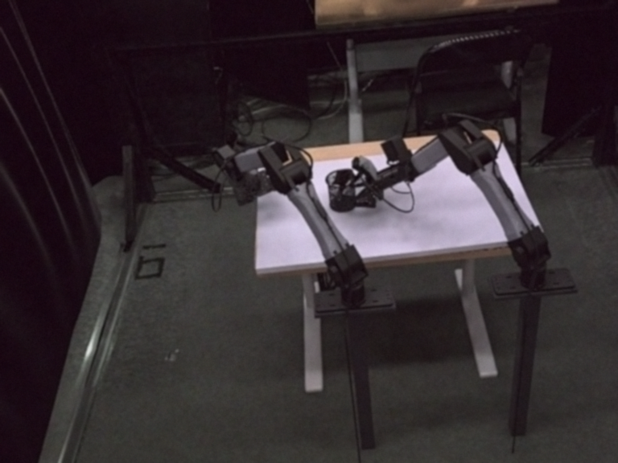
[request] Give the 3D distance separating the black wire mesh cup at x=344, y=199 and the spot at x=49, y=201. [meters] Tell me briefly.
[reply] Roughly 1.05m.
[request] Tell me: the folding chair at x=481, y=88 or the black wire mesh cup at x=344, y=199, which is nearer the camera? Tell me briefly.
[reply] The black wire mesh cup is in front.
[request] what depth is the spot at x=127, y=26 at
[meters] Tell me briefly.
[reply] 3.22m.
